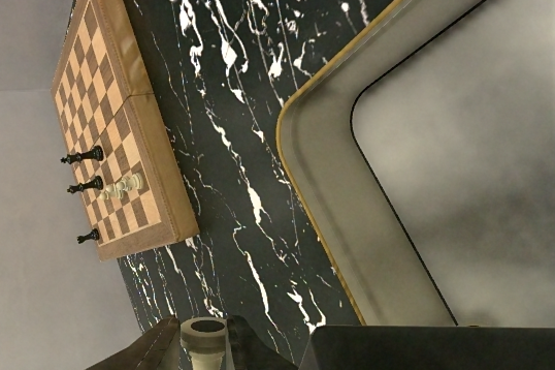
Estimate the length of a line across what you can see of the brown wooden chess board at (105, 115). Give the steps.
Real span ≈ 28.3 cm
Opposite edges: (72, 14), (150, 248)
Span in the image = √((150 − 72)² + (248 − 14)²) = 247 px
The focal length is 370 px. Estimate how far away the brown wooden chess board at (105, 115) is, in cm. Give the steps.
Distance from the camera = focal length × real span ÷ span in the image = 370 × 28.3 ÷ 247 = 42.4 cm
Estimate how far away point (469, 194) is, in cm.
14.9
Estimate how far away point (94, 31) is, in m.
0.38
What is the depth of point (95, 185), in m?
0.46
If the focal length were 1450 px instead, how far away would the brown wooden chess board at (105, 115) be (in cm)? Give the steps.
Distance from the camera = focal length × real span ÷ span in the image = 1450 × 28.3 ÷ 247 = 166.1 cm
